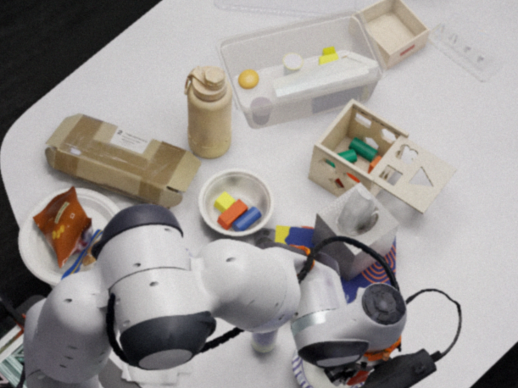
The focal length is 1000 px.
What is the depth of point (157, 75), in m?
2.257
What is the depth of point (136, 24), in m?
2.324
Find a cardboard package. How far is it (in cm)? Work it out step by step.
Position in the image: (150, 174)
Endpoints: (50, 136), (189, 184)
Size in pixels = sqrt((189 - 50)^2 + (184 - 136)^2) = 147 px
Real size: about 31.6 cm
Distance = focal length * real size / size in pixels = 1000 * 31.6 / 147 = 215.0 cm
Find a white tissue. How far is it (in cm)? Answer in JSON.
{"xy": [360, 205], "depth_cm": 183.4}
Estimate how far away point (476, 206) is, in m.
2.104
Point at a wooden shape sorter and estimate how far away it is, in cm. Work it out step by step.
Position in the image: (403, 191)
Endpoints: (323, 133), (431, 202)
Size in pixels = sqrt((431 - 323)^2 + (202 - 133)^2) = 128 px
Real size: about 25.5 cm
Distance = focal length * real size / size in pixels = 1000 * 25.5 / 128 = 199.2 cm
